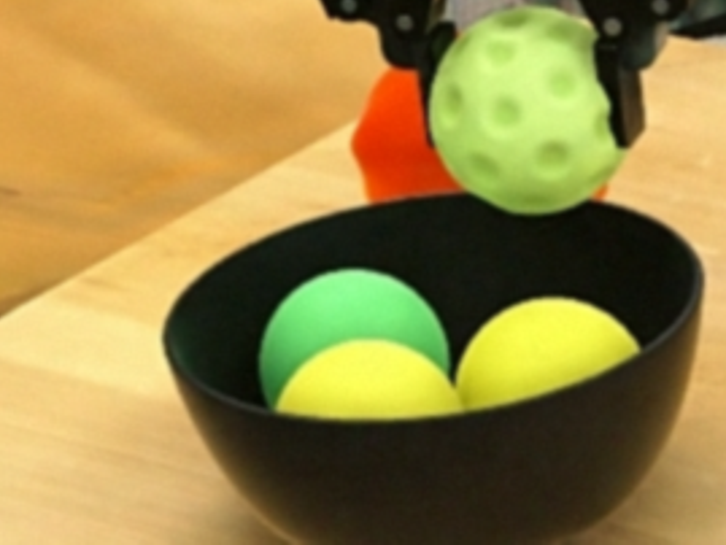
For the light green bumpy ball located at <541, 141>, is its width over 0.04 m? (yes/no)
=> yes
